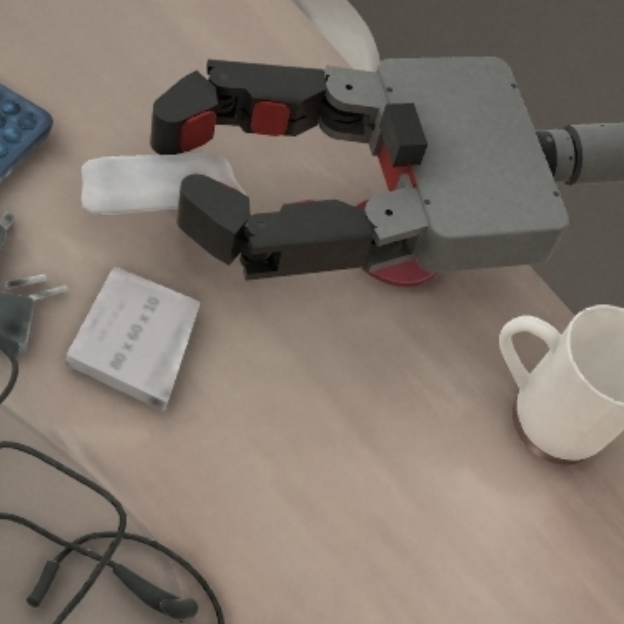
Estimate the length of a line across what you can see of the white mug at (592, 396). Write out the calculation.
Actual span ≈ 10.7 cm
Edges: (578, 313), (602, 447)
Apparent span = √((602 - 578)² + (447 - 313)²) = 136 px
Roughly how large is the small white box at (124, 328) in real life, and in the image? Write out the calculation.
Actual span ≈ 7.1 cm
Edges: (90, 312), (182, 357)
Apparent span = √((182 - 90)² + (357 - 312)²) = 102 px
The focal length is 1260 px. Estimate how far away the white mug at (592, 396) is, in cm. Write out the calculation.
Distance from the camera = focal length × actual span / apparent span = 1260 × 10.7 / 136 = 99.1 cm
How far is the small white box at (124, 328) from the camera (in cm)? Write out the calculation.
Distance from the camera = focal length × actual span / apparent span = 1260 × 7.1 / 102 = 87.7 cm
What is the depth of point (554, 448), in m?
0.968
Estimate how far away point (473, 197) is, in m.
0.942
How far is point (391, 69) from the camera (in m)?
0.985
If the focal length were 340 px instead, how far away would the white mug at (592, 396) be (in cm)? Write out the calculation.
Distance from the camera = focal length × actual span / apparent span = 340 × 10.7 / 136 = 26.7 cm
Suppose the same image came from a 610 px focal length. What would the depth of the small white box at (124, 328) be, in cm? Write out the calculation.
Distance from the camera = focal length × actual span / apparent span = 610 × 7.1 / 102 = 42.5 cm
